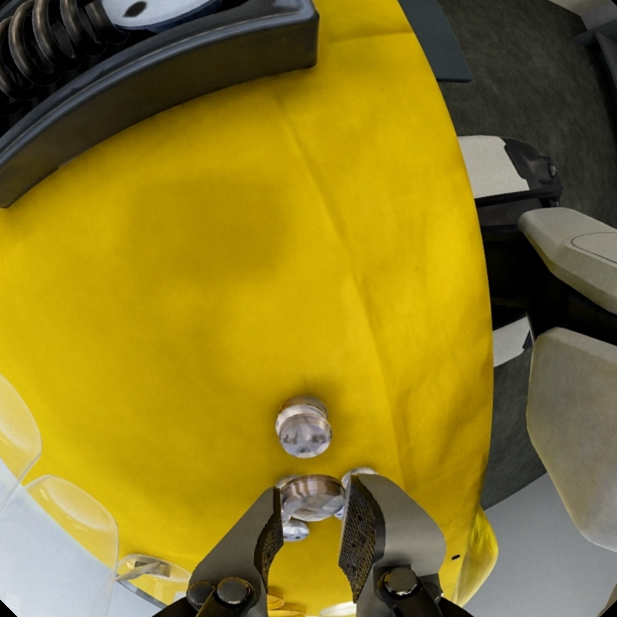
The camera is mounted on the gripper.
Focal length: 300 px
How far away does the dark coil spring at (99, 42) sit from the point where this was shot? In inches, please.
Approx. 3 in.
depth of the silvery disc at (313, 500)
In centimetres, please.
Approx. 9 cm.
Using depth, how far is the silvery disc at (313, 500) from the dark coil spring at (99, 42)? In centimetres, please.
Approx. 22 cm.
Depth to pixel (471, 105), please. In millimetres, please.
Approx. 790 mm.
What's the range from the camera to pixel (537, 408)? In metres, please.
Approx. 0.20 m.
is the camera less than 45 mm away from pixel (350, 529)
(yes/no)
No.
